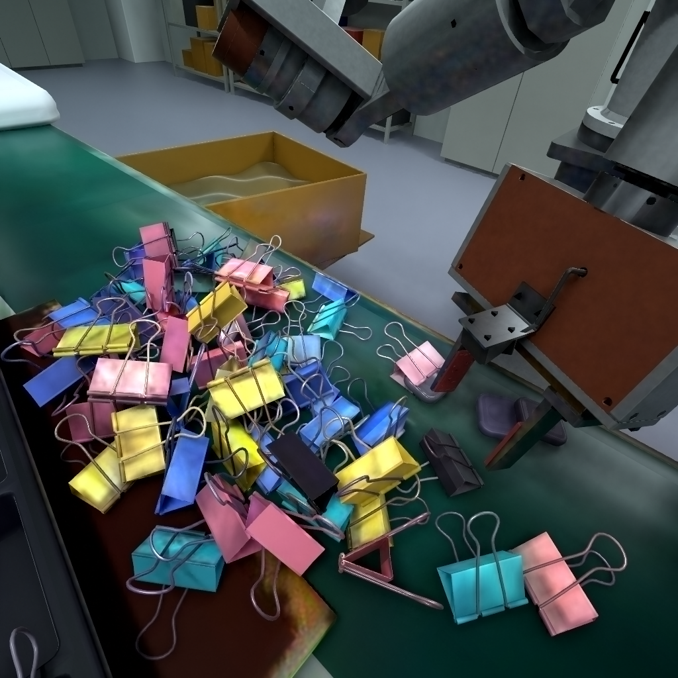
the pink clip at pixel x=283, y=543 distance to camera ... 10 inches.
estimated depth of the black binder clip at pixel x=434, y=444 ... 13 inches.
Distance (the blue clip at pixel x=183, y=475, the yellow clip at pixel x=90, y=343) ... 5 inches.
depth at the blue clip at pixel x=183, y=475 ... 11 inches.
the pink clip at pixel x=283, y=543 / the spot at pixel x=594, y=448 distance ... 12 inches.
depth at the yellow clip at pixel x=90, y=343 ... 12 inches.
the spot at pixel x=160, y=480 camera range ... 12 inches.
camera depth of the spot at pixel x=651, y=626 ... 10 inches.
